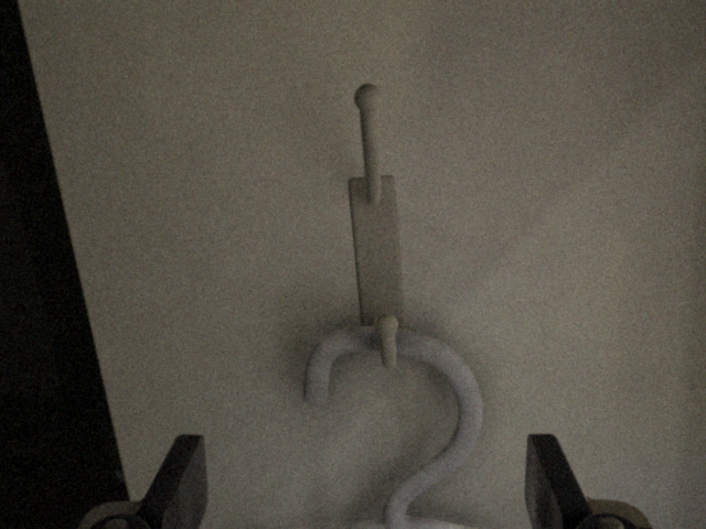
[INFO] distance camera to the point at (x=300, y=190) (mm): 268
[INFO] dist the point at (x=300, y=190) to the point at (x=127, y=364) (mm): 100
[INFO] camera range to the point at (x=703, y=61) (mm): 254
